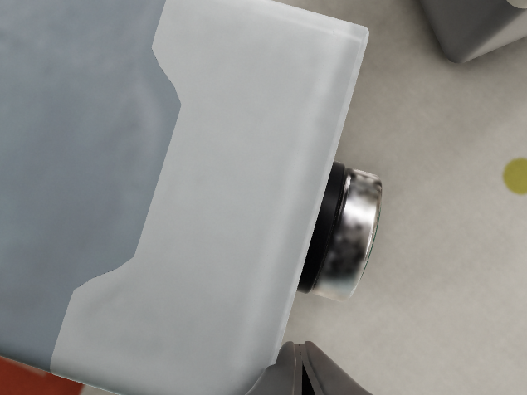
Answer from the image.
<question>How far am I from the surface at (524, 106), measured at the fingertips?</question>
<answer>Around 10.3 cm</answer>
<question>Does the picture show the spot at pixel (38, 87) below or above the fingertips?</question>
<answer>Above</answer>
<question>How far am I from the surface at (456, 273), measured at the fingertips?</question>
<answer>Around 6.7 cm</answer>
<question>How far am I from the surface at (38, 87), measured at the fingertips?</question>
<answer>Around 7.0 cm</answer>
